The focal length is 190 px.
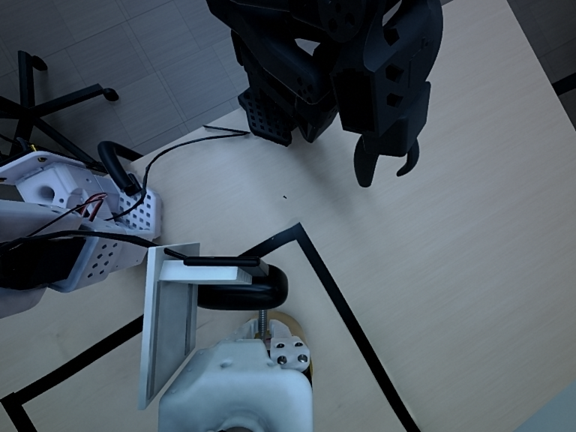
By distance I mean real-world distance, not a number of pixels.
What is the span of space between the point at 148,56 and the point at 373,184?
1.35m

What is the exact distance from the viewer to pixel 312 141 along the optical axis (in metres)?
0.22

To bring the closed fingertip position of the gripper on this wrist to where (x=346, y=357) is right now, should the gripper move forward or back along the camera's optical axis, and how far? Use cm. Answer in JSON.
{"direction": "forward", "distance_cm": 8.0}

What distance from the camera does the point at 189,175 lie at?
24.5cm

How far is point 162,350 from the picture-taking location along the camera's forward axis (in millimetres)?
81

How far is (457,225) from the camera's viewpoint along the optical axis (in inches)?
10.56

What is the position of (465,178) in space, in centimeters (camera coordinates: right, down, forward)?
(25.9, -5.4, 27.1)

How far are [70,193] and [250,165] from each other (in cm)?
17.8

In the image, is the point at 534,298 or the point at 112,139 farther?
the point at 112,139

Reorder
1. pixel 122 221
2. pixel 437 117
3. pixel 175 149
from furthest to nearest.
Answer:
pixel 437 117 > pixel 175 149 > pixel 122 221

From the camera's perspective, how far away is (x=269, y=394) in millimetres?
76

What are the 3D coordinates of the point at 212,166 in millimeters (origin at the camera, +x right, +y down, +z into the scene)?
(-101, -67, 247)

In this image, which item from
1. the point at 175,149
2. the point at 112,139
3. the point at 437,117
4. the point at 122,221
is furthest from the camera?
the point at 112,139

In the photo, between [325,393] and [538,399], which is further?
[538,399]

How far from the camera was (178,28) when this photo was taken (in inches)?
38.44

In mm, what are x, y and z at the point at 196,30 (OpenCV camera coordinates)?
(-484, -986, 983)

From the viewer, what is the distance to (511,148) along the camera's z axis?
27.6cm

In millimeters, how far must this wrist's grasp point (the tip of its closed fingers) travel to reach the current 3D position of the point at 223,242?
122

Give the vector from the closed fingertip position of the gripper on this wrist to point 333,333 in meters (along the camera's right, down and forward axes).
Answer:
(0.073, 0.061, 0.080)

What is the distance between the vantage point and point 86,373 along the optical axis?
0.23 metres

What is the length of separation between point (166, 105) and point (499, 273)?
4.407 ft

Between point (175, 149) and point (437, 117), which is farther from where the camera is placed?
point (437, 117)

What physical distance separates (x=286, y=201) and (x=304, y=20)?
0.569ft

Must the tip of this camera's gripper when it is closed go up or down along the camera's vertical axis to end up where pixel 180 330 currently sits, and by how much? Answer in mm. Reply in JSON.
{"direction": "up", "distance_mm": 41}

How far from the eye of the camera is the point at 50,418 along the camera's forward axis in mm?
228

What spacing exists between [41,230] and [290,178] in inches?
8.49

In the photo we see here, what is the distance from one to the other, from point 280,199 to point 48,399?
14.93 inches
